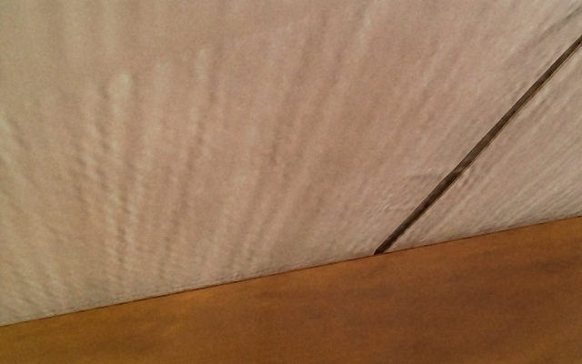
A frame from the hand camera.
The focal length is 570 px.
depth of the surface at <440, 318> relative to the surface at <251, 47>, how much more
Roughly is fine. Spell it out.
ten centimetres
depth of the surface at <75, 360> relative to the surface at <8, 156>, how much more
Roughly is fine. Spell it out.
eight centimetres
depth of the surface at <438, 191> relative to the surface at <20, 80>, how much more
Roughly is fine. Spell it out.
eight centimetres
